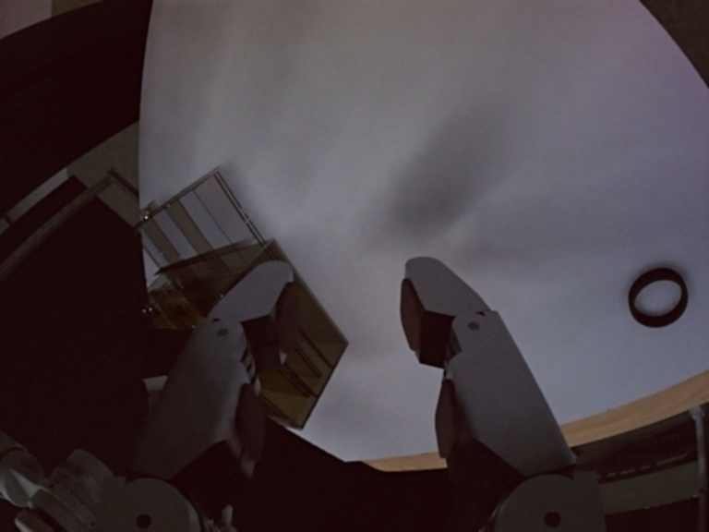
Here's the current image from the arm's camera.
[INFO] the dark ring at <654, 320> z-depth: 173 mm
[INFO] viewer distance to the surface at <705, 72>: 365 mm
[INFO] farther-by the surface at <685, 285> vs the surface at <590, 33>: 40 mm
